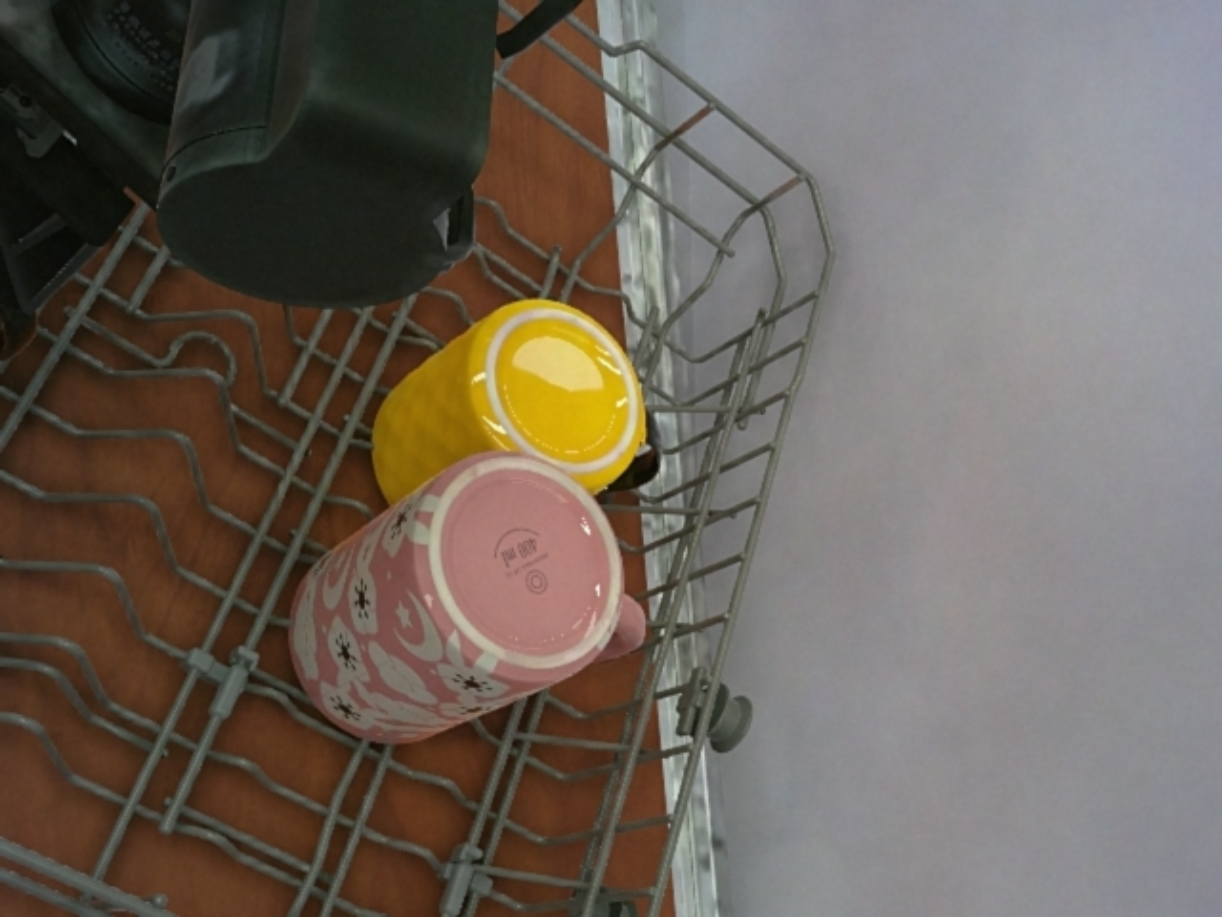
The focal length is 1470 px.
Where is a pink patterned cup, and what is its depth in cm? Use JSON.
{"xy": [468, 614], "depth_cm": 49.1}
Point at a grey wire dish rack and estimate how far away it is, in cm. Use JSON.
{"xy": [695, 709], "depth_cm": 58.0}
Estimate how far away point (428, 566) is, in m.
0.488
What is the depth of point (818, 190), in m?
0.710
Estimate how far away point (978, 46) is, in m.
0.660
